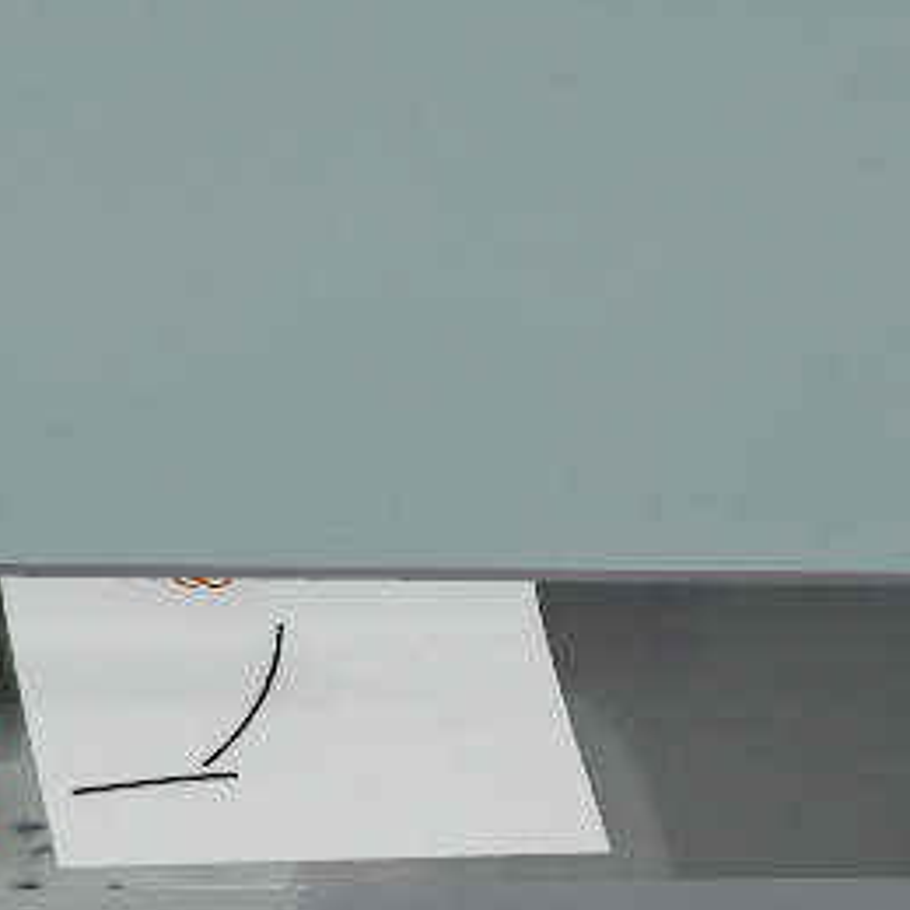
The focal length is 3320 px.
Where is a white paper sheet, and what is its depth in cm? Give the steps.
Position in the image: (407, 736)
Endpoints: (28, 723), (566, 708)
Span in pixels = √((566 - 28)² + (723 - 708)²) = 538 px
Actual span ≈ 29.5 cm
Distance = focal length × actual span / span in pixels = 3320 × 29.5 / 538 = 182.0 cm
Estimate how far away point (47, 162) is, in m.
1.16
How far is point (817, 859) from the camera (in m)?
1.77
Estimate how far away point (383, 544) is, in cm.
136.3
